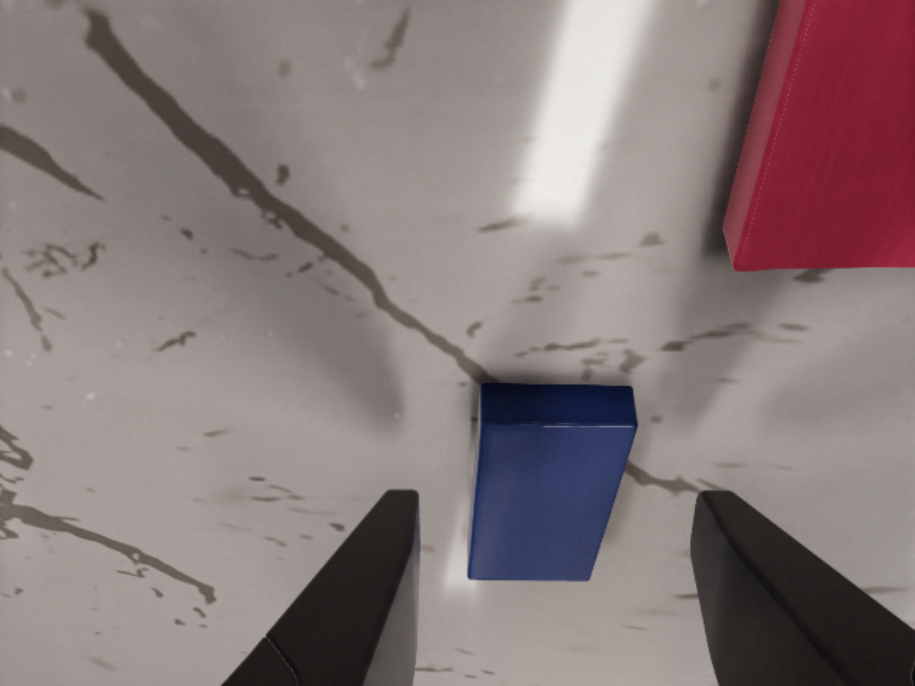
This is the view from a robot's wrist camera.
* **lateral correction for the point at (139, 459):** Left.
* **lateral correction for the point at (162, 642):** Left.
* **lateral correction for the point at (238, 653):** Left.
* **lens-to-point at (238, 653) distance:** 19cm.
